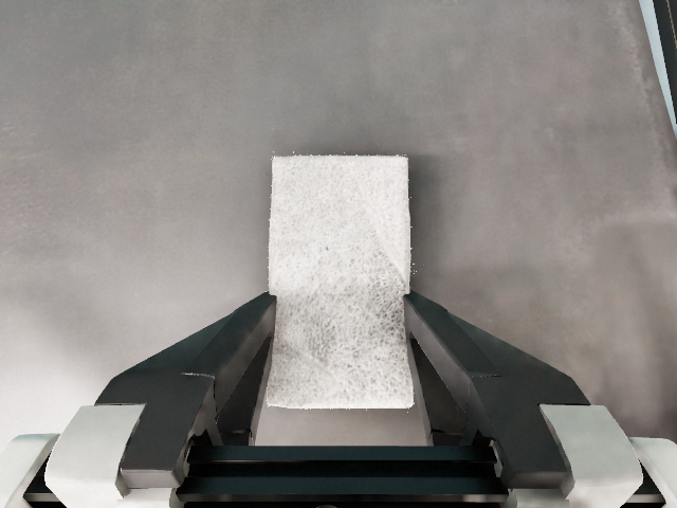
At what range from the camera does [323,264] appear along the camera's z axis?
142mm

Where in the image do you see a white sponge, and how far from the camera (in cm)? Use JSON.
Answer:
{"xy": [333, 352], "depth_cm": 13.7}

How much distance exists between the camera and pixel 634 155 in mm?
175

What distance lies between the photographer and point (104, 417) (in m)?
0.074

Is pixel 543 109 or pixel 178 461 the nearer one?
pixel 178 461

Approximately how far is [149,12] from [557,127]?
22.4cm

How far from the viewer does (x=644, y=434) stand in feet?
0.513

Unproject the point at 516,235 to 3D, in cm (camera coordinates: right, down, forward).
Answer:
(8.7, -0.9, 17.1)

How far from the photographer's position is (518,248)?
0.170 meters

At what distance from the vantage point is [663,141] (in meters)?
0.174

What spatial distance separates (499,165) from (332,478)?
0.525 feet

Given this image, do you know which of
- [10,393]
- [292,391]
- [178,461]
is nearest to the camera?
[178,461]

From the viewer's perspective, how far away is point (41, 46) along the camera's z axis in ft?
0.609

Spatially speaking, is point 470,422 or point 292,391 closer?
point 470,422

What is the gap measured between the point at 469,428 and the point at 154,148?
183 millimetres

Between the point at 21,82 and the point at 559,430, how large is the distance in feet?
0.879

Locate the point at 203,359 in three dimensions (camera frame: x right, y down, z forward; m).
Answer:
(-0.034, 0.027, 0.090)

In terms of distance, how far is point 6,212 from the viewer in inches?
6.83
